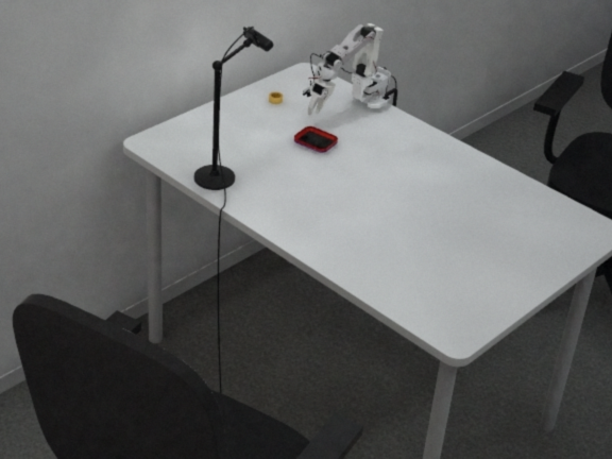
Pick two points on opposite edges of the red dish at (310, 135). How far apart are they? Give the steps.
True size ~ 10.6 cm
Opposite edges: (299, 131), (332, 145)
Size in the image = sqrt((332 - 299)**2 + (145 - 131)**2) = 36 px
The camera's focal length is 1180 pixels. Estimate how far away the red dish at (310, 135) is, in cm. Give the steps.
Distance from the camera = focal length * true size / size in the image = 1180 * 10.6 / 36 = 347.4 cm
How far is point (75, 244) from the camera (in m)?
3.394
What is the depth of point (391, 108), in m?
3.504
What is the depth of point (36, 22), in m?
2.918
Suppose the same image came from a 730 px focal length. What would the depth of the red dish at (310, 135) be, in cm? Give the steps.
Distance from the camera = focal length * true size / size in the image = 730 * 10.6 / 36 = 214.9 cm
